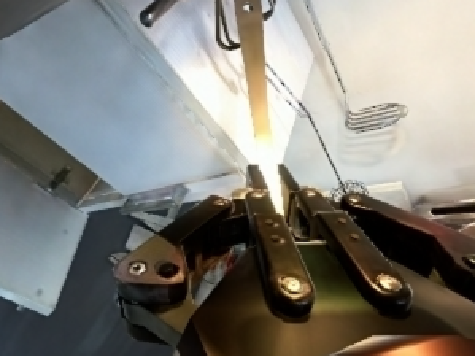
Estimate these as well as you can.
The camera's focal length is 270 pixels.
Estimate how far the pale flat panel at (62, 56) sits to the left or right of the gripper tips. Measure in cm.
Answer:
Left: 19.4cm.
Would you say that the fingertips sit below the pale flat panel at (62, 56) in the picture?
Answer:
Yes.
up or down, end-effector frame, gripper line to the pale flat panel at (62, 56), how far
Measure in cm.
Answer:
Up: 6.9cm.
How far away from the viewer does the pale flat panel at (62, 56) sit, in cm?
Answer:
29.8cm.
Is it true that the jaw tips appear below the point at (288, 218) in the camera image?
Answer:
No.
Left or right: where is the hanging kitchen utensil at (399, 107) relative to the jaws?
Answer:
Right.
